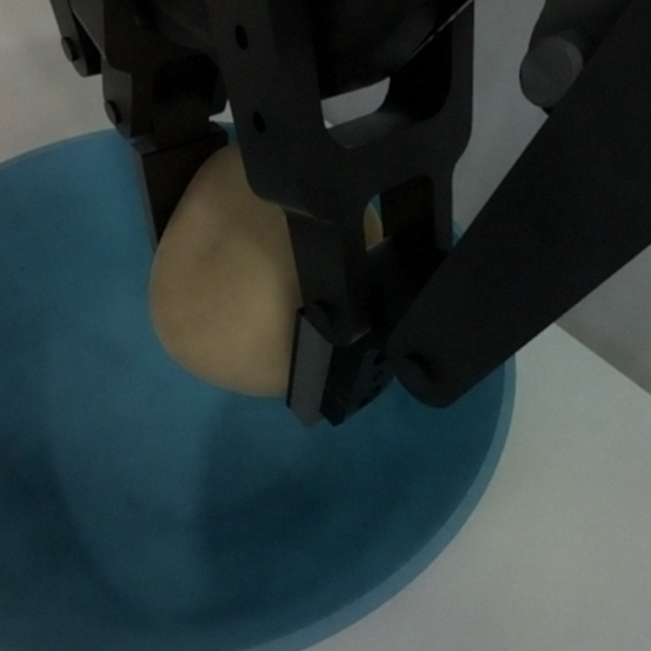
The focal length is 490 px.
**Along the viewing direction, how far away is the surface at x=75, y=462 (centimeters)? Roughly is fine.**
15 centimetres

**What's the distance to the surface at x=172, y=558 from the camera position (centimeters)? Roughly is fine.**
14 centimetres

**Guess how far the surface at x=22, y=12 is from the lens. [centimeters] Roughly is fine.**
37 centimetres

